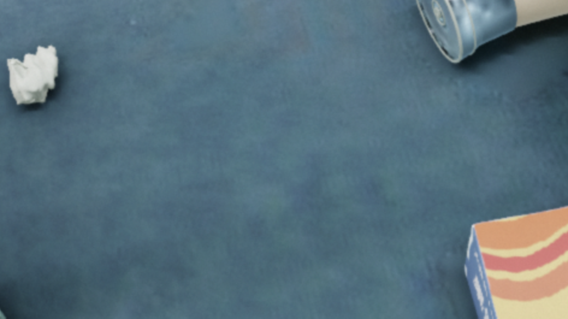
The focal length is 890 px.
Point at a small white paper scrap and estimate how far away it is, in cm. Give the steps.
Location: (37, 81)
Edges: (31, 54), (37, 102)
Size in the image = √((37 - 31)² + (102 - 54)²) = 48 px
Actual size ≈ 2.9 cm
Depth = focal length × actual size / size in the image = 890 × 2.9 / 48 = 53.8 cm
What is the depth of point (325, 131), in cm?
49.0
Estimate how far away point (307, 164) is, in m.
0.481
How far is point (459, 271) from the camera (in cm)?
43.2
